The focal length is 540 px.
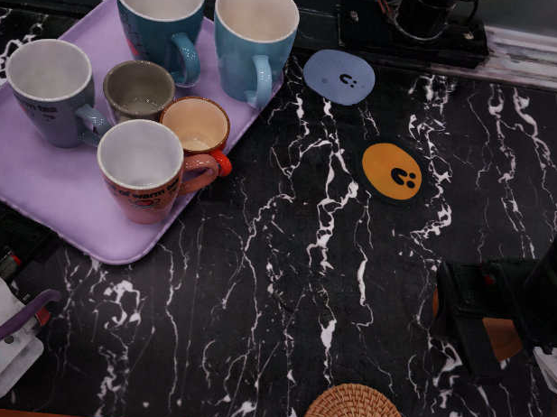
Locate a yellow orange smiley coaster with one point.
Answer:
[395, 177]

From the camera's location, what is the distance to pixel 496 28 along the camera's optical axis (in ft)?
2.455

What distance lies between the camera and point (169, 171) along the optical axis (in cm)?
50.9

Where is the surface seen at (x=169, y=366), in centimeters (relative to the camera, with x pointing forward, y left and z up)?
(46.4, 9.4, -13.7)

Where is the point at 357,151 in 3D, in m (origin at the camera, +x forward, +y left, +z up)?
(0.603, -0.088, 0.064)

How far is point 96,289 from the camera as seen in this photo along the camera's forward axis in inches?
19.09

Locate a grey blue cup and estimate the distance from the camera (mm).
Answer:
(63,119), 486 mm

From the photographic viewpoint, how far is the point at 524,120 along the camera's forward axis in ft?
2.212

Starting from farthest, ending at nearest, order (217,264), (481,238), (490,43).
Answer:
(490,43) > (481,238) > (217,264)

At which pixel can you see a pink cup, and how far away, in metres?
(133, 179), 0.523 metres

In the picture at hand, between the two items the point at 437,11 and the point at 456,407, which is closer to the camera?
the point at 456,407

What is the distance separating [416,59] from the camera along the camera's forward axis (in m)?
0.700

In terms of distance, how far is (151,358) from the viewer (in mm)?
464

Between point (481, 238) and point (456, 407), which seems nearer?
point (456, 407)

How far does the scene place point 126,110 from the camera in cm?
51.0

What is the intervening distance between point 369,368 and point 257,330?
110mm

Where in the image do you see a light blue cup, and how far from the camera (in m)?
(243, 68), 0.543 m

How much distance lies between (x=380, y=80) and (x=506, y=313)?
1.215ft

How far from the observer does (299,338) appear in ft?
1.621

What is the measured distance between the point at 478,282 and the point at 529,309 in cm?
4.6

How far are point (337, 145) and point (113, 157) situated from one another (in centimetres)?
24.6

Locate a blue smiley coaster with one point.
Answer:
[331, 67]
